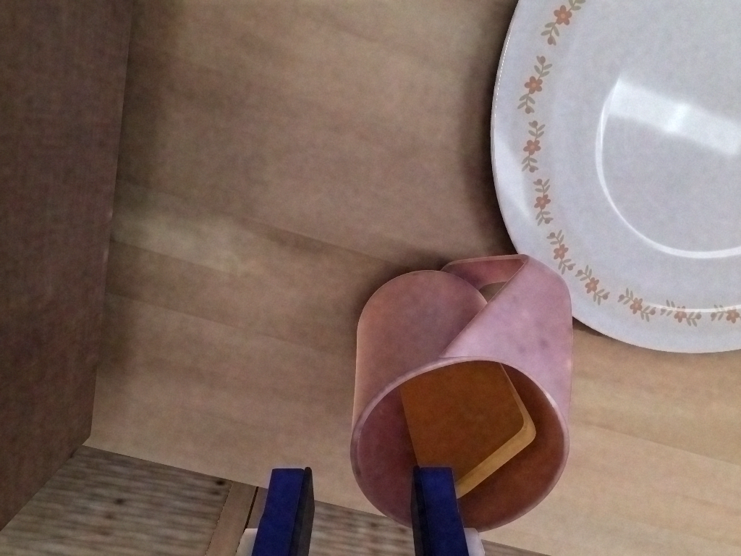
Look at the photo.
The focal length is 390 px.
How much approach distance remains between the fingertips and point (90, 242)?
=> Approximately 6.6 cm
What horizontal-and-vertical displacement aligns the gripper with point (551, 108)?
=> Right 8.9 cm, then up 11.4 cm
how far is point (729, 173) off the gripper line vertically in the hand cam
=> Up 8.4 cm
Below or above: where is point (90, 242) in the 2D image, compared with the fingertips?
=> Above
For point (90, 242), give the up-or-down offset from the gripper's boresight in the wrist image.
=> Up 6.2 cm
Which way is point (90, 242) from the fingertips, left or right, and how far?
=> Left 11.5 cm
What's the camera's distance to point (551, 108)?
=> Approximately 18.5 cm
